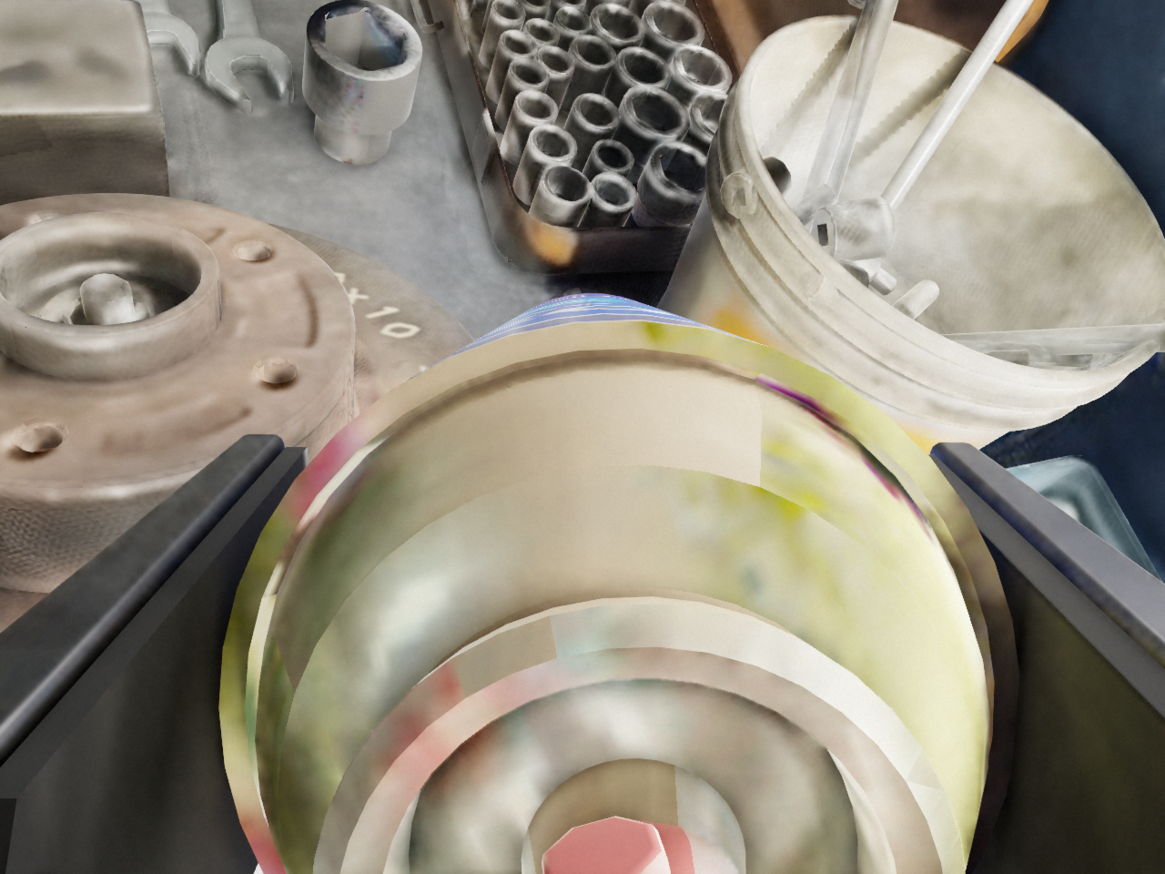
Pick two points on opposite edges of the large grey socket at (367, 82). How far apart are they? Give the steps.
Real size ≈ 5.3 cm
Edges: (302, 78), (415, 86)
Apparent size = √((415 − 302)² + (86 − 78)²) = 113 px
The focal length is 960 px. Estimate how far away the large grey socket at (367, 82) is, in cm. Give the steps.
Distance from the camera = focal length × real size ÷ apparent size = 960 × 5.3 ÷ 113 = 45.0 cm
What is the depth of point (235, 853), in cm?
7.3
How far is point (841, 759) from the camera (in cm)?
4.5
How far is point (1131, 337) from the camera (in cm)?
34.1
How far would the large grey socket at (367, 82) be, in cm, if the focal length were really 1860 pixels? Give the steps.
Distance from the camera = focal length × real size ÷ apparent size = 1860 × 5.3 ÷ 113 = 87.2 cm
